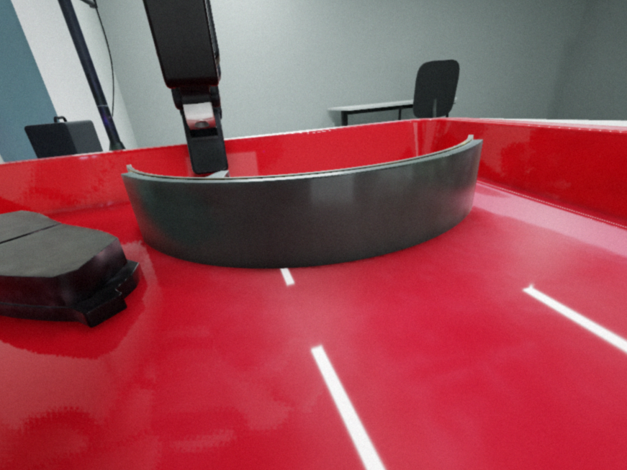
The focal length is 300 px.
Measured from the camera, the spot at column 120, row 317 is 82 mm away.
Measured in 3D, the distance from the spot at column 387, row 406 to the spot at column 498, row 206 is 116 mm.
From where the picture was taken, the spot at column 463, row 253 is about 101 mm away.
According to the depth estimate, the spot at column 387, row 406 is 53 mm from the camera.
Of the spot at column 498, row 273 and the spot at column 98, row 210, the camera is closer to the spot at column 498, row 273.
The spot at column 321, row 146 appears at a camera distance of 207 mm.
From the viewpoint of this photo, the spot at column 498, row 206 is 137 mm away.
